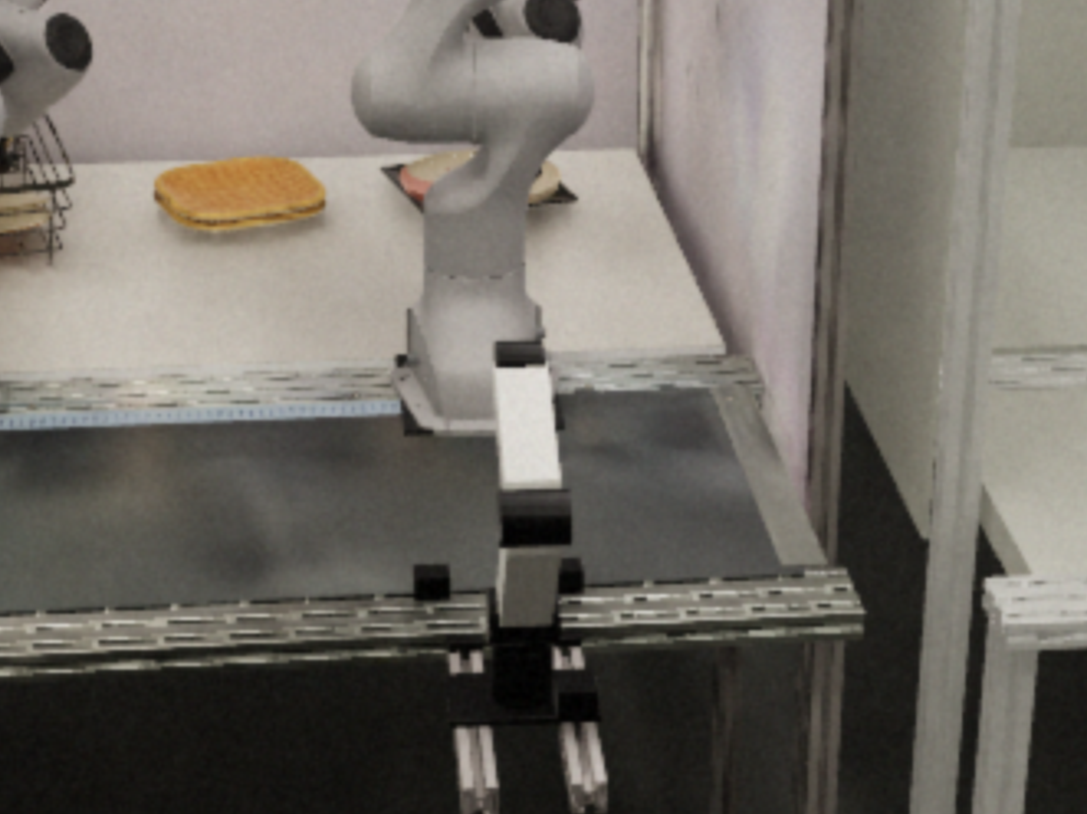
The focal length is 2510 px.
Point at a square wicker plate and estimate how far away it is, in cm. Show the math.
Position in the image: (297, 188)
Opposite edges: (164, 199), (317, 177)
Size in pixels = sqrt((317 - 164)^2 + (199 - 177)^2) = 155 px
Physical size: about 20.5 cm
Depth = focal length * physical size / size in pixels = 2510 * 20.5 / 155 = 332.0 cm
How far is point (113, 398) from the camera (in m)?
2.721
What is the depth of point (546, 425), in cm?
202.4
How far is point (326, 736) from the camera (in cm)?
351.1
